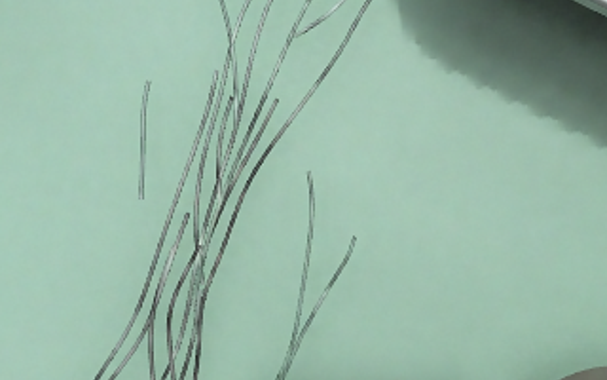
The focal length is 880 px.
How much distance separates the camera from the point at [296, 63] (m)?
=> Roughly 0.215 m
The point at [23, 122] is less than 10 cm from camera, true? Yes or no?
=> No
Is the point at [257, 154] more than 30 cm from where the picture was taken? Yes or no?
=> No
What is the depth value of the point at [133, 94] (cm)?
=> Roughly 22.0 cm
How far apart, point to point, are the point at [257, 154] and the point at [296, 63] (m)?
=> Roughly 0.024 m
